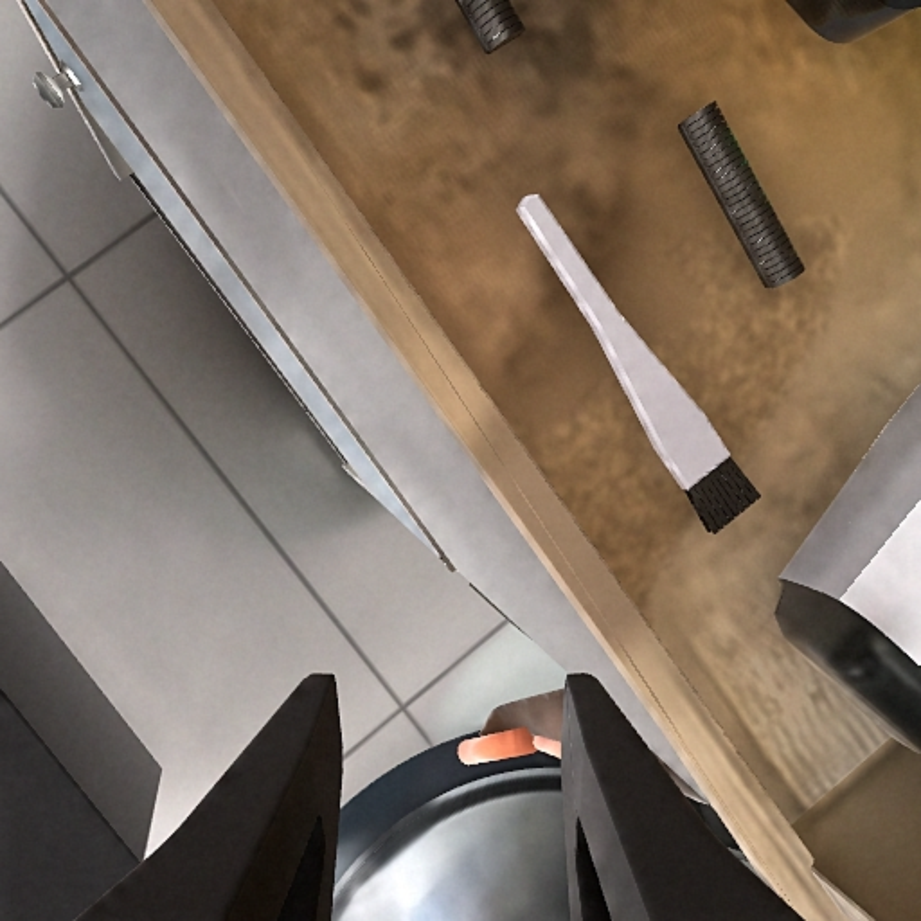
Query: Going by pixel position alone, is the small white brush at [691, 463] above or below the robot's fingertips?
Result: above
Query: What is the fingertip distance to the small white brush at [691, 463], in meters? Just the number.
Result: 0.091
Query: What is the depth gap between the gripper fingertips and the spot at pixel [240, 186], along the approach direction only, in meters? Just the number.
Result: 0.156
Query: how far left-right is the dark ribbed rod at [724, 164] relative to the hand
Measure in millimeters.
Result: right: 50
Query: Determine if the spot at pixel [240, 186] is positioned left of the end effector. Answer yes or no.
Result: yes
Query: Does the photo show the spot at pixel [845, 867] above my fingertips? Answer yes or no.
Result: no
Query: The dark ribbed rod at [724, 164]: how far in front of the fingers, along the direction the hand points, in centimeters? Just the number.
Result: 10.2
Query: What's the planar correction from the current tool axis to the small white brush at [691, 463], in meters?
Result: right: 0.045, down: 0.014
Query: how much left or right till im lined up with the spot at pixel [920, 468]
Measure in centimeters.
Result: right: 8.2
